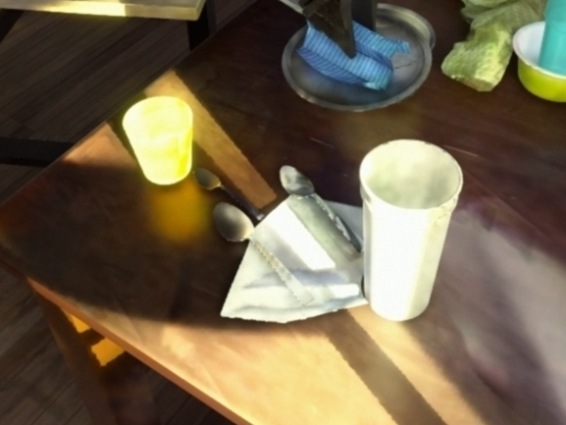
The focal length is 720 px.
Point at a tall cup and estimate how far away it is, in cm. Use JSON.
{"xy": [407, 228], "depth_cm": 63.2}
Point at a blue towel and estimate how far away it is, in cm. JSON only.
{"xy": [369, 41], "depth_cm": 89.1}
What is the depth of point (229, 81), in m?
1.044
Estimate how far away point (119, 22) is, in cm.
253.5
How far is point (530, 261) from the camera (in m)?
0.791
